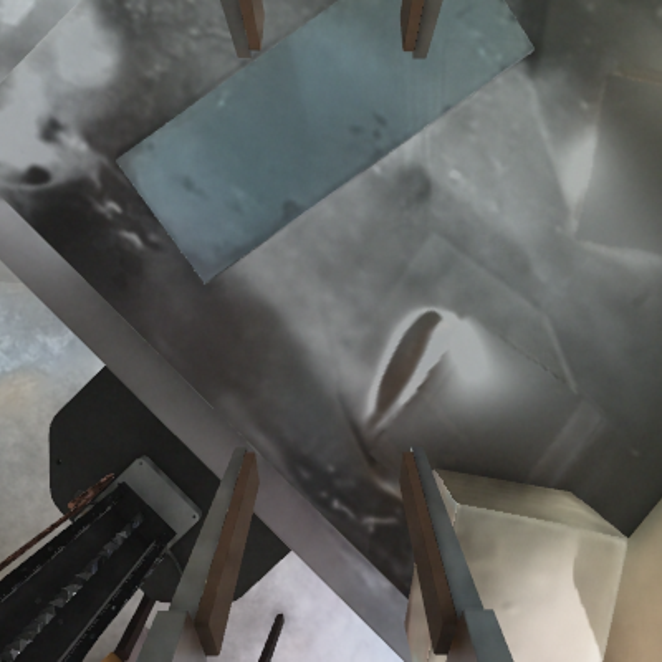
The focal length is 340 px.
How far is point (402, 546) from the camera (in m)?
0.177
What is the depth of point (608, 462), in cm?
17.5
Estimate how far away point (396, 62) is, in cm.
16.2
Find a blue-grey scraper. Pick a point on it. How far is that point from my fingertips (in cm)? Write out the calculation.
Where the fingertips would meet: at (329, 467), depth ≈ 11.4 cm
Blue-grey scraper: at (292, 148), depth ≈ 16.4 cm
Forward = object depth − fingertip depth = 16.4 − 11.4 = 5.0 cm
Right of the fingertips ≈ -1.9 cm
Down from the fingertips ≈ -13.5 cm
Distance = √(forward² + right² + down²) = √(5.0² + (-1.9)² + (-13.5)²) = 14.5 cm
